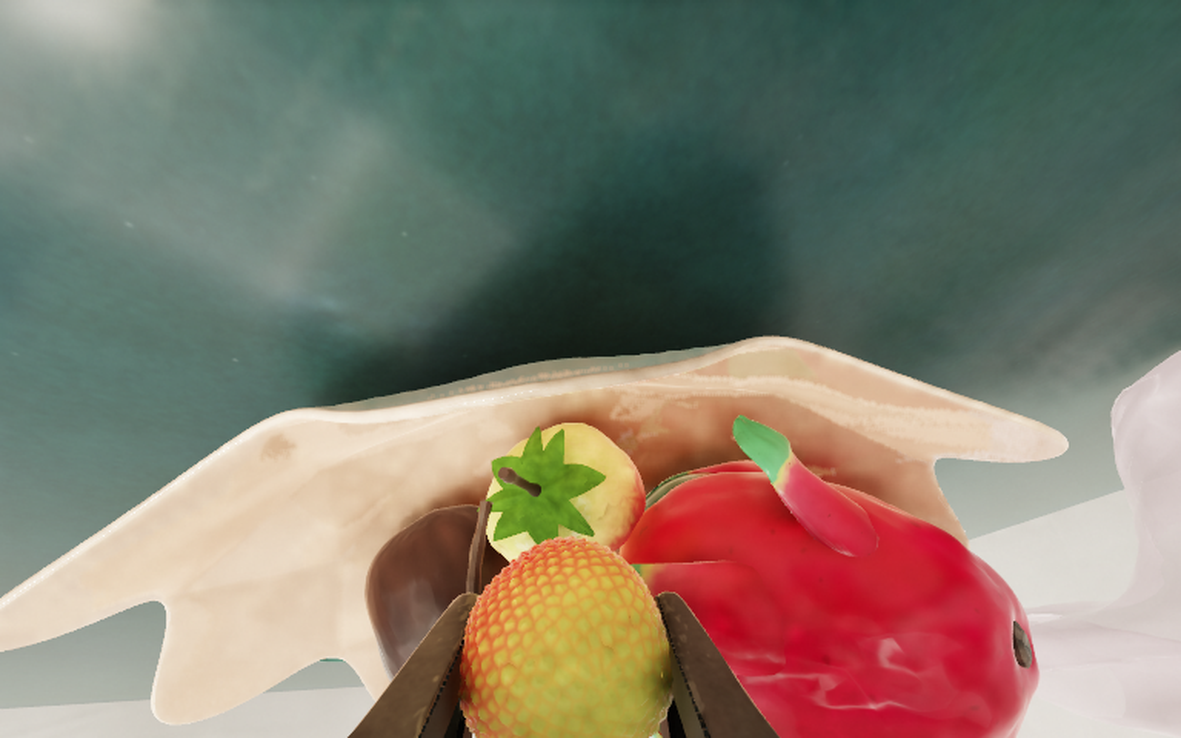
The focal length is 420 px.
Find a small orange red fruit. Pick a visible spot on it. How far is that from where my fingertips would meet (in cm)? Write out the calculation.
Where the fingertips would meet: pixel (569, 610), depth ~ 9.0 cm
Small orange red fruit: pixel (589, 648), depth ~ 6.5 cm
Forward = object depth - fingertip depth = 6.5 - 9.0 = -2.5 cm
Right of the fingertips ~ 0.4 cm
Down from the fingertips ~ -0.9 cm
Distance = sqrt(forward**2 + right**2 + down**2) = sqrt((-2.5)**2 + 0.4**2 + (-0.9)**2) = 2.7 cm
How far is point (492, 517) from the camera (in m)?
0.134
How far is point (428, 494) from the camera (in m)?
0.169
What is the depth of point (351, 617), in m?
0.171
